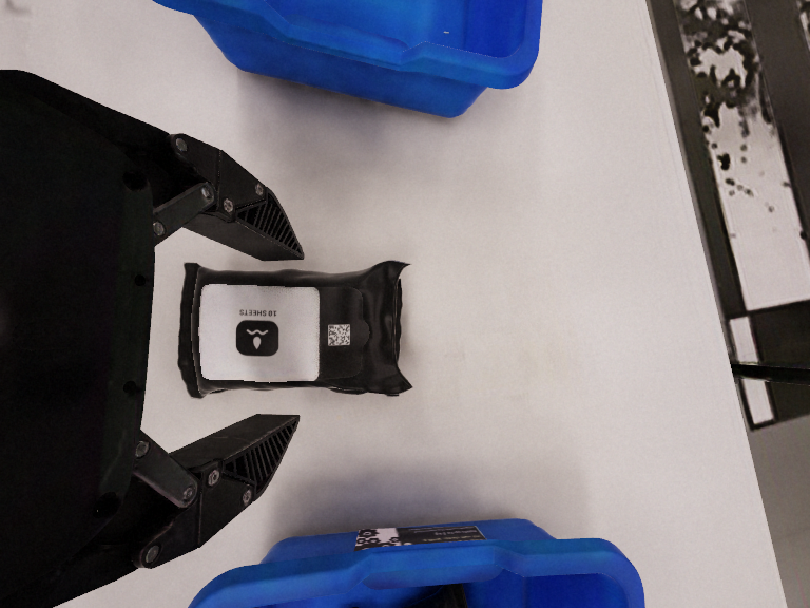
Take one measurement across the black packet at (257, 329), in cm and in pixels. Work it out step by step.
Real size ≈ 12.9 cm
Edge pixels: (179, 331), (395, 328)
Size in pixels = √((395 − 179)² + (331 − 328)²) = 216 px
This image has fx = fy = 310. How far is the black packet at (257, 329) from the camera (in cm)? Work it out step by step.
Distance = focal length × real size ÷ size in pixels = 310 × 12.9 ÷ 216 = 18.5 cm
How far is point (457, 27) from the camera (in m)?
0.274
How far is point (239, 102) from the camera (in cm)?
23.7
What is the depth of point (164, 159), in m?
0.099
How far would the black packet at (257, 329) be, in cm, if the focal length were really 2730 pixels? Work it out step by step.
Distance = focal length × real size ÷ size in pixels = 2730 × 12.9 ÷ 216 = 163.0 cm
